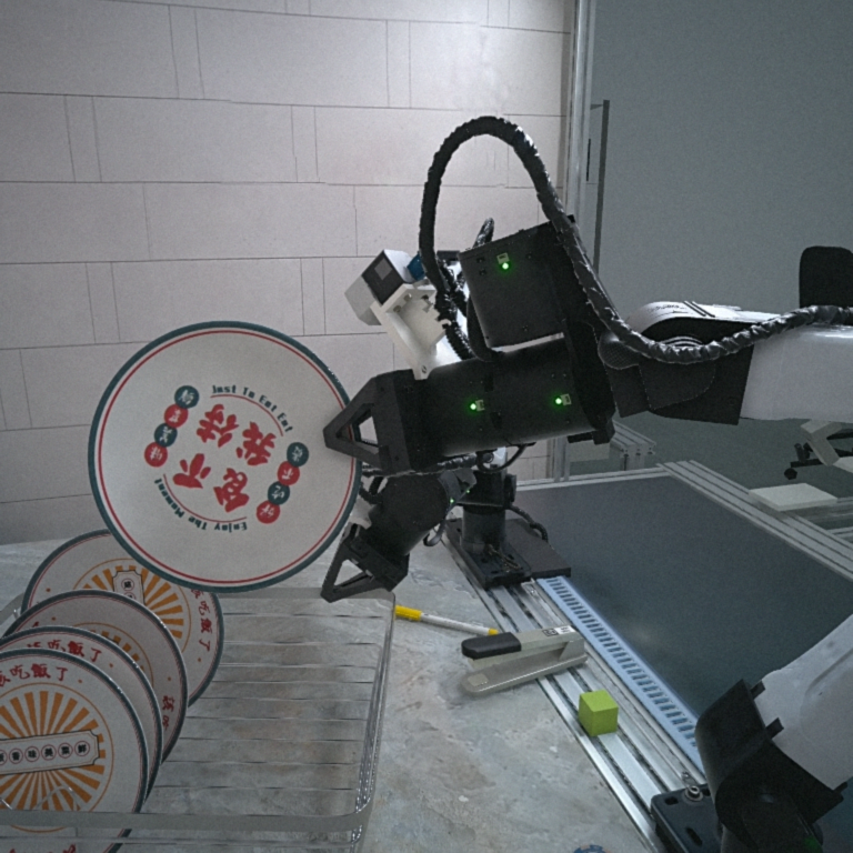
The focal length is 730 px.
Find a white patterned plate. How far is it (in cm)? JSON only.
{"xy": [196, 428], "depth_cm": 55.3}
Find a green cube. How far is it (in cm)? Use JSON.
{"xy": [604, 709], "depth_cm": 72.0}
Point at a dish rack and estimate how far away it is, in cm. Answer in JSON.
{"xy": [276, 822], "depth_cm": 49.1}
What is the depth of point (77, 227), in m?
1.13
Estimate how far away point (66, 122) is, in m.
1.09
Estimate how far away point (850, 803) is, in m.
0.65
